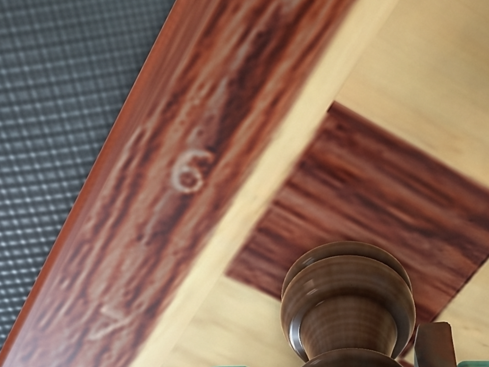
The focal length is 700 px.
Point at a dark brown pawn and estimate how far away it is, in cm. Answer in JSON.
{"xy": [347, 331], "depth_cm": 7.2}
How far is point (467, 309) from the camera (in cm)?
10.3
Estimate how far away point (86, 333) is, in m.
0.107
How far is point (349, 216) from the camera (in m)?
0.096
